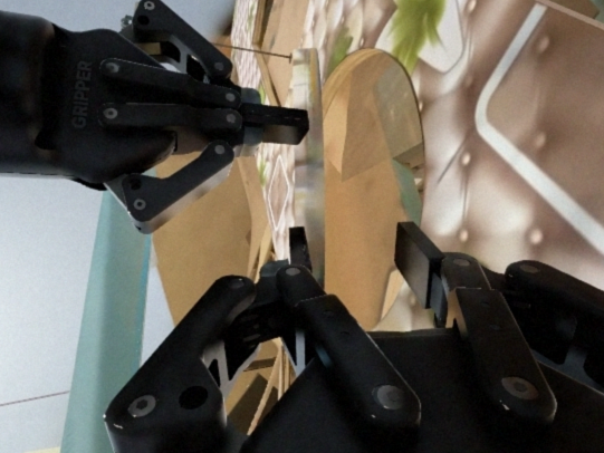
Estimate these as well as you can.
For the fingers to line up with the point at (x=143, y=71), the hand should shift 3.9 inches to the left.
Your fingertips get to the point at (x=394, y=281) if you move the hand 2.4 inches to the right, 3.2 inches down and 3.9 inches forward.
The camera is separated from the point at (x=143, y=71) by 7.1 inches.
